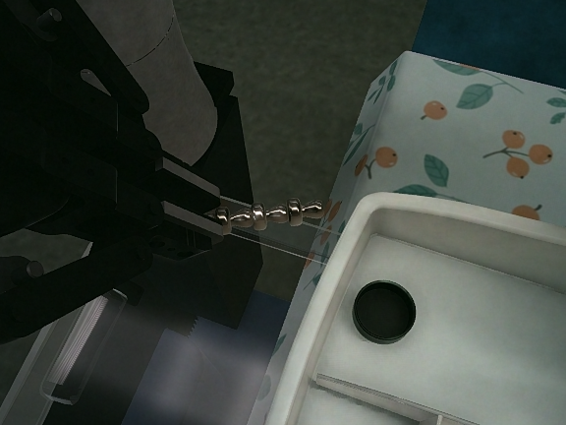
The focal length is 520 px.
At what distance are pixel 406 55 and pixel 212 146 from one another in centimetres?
23.7

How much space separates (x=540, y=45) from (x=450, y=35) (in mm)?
97

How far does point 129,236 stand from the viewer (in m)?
0.17

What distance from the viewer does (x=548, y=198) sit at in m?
0.50

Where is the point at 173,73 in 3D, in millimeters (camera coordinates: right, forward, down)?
(-90, 427, -114)

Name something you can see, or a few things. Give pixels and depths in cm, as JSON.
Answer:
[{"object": "black round cap", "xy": [395, 317], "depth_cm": 25.3}]

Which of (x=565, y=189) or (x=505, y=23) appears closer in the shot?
(x=565, y=189)

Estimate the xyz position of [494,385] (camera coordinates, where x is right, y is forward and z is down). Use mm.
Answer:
(96, 240, 79)

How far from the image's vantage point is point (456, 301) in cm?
25.8

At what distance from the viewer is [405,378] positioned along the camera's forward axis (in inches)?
9.55

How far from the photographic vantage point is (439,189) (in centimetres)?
50.6

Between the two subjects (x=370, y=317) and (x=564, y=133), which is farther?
(x=564, y=133)

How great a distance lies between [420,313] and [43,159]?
0.19m

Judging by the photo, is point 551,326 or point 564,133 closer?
point 551,326

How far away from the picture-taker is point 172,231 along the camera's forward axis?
0.634 feet

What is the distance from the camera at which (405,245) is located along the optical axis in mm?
272

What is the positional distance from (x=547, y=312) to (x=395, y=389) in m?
0.08

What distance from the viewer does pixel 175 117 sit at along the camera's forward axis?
45.8cm
